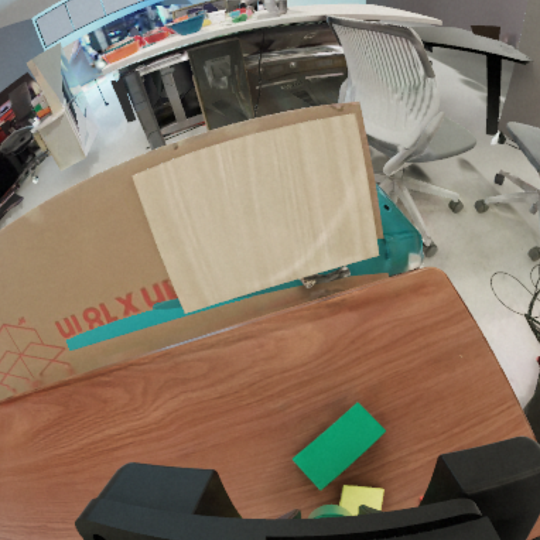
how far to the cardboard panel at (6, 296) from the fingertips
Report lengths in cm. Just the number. 39.8
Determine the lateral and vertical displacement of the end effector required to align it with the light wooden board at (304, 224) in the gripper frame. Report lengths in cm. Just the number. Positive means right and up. (-1.5, 14.3)
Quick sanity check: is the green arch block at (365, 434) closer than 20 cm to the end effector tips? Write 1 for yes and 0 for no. 1
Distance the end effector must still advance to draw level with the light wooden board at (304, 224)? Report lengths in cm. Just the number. 20.4
